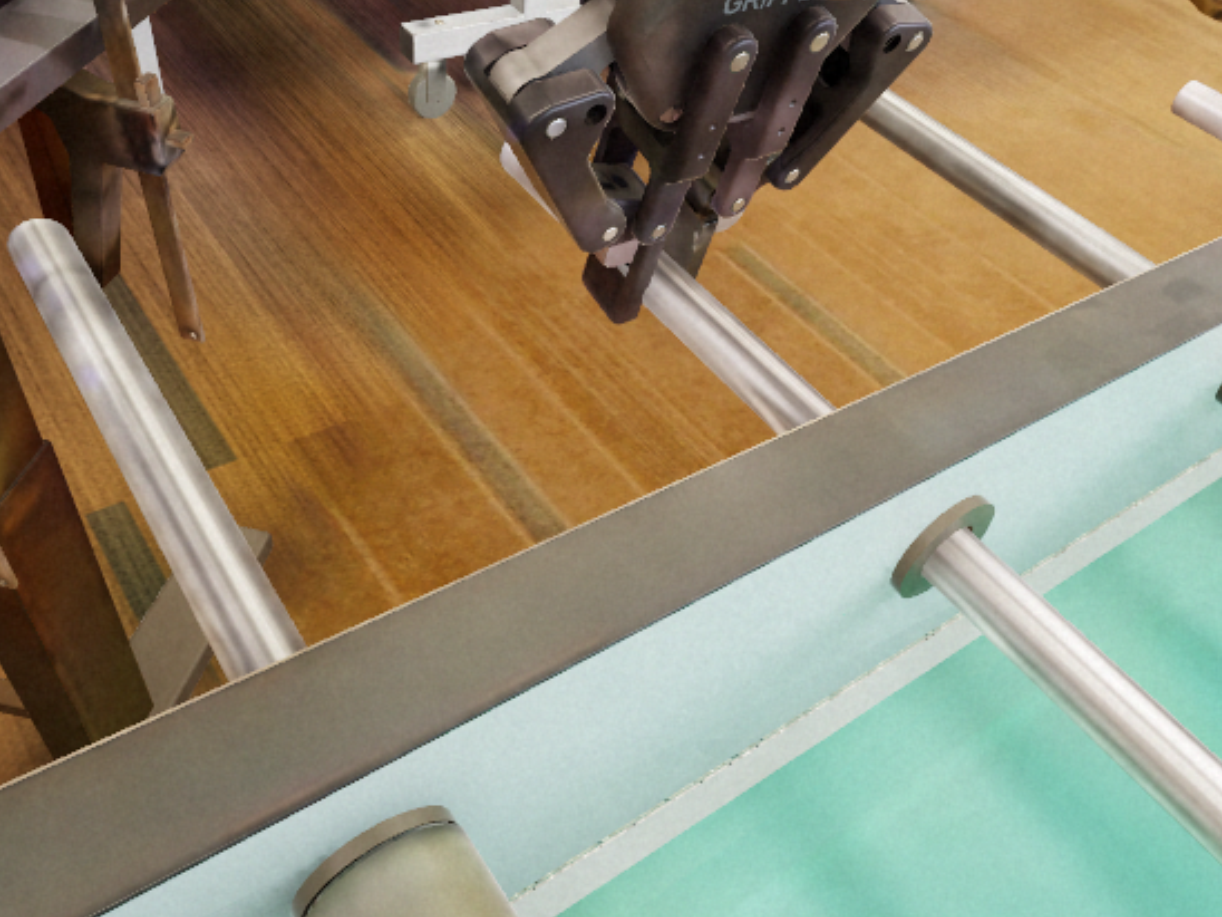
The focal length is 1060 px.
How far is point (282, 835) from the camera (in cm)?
15.9
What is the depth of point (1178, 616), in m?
0.355
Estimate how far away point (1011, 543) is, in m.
0.302
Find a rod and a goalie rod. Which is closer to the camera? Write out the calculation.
Rod: at (982, 170), depth ≈ 38.3 cm
Goalie rod: at (195, 512), depth ≈ 22.4 cm
Compare the depths: 22.4 < 38.3
Closer to the camera: goalie rod
